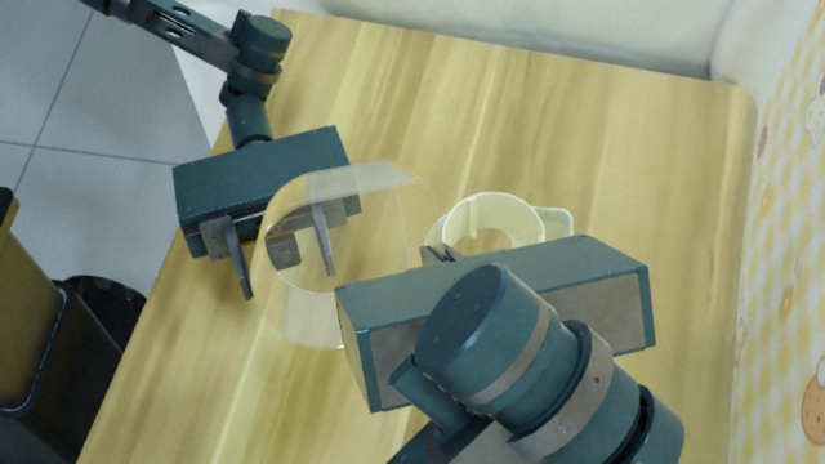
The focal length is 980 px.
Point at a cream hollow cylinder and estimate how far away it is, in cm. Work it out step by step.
Pixel: (484, 208)
Endpoints: (444, 220), (539, 217)
Span in the image = √((539 − 444)² + (220 − 217)²) = 95 px
True span ≈ 7.7 cm
Distance from the camera = focal length × true span / span in the image = 980 × 7.7 / 95 = 79.4 cm
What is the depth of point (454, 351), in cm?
31.8
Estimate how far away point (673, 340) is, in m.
0.97
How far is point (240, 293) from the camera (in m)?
1.02
